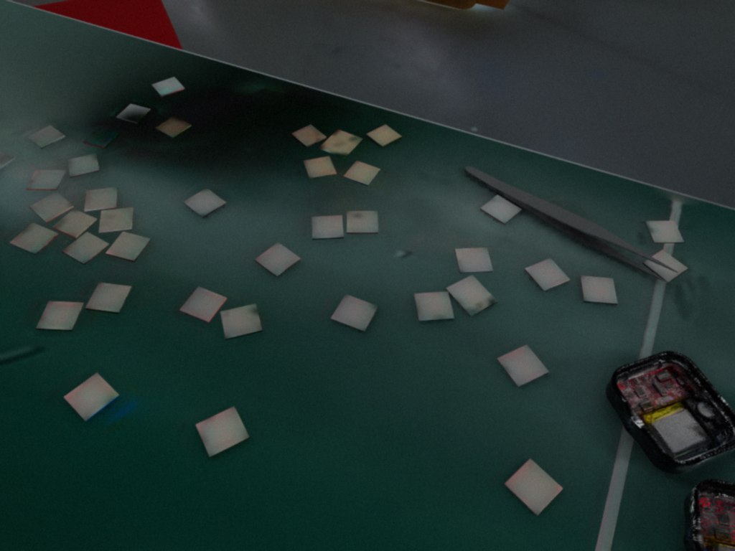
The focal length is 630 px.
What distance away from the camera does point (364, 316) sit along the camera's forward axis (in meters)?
0.279

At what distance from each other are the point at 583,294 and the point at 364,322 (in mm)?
102

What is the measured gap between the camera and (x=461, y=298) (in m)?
0.286

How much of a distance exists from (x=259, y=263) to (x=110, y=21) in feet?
2.743

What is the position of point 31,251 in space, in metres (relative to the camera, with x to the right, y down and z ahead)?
(-0.162, -0.012, 0.301)

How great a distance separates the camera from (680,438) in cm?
23.9

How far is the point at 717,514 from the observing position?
219 millimetres

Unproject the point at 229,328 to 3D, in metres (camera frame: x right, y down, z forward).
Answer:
(-0.060, 0.023, 0.274)

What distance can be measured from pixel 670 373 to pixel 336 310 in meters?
0.142

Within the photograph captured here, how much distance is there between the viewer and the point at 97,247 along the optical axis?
0.303m

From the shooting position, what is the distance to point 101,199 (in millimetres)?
325

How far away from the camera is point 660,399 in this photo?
248 mm

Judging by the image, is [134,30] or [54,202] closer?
[54,202]

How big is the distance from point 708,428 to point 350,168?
209 millimetres

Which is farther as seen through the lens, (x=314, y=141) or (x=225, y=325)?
(x=314, y=141)

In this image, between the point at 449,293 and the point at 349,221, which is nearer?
the point at 449,293

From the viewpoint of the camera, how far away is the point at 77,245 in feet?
0.998
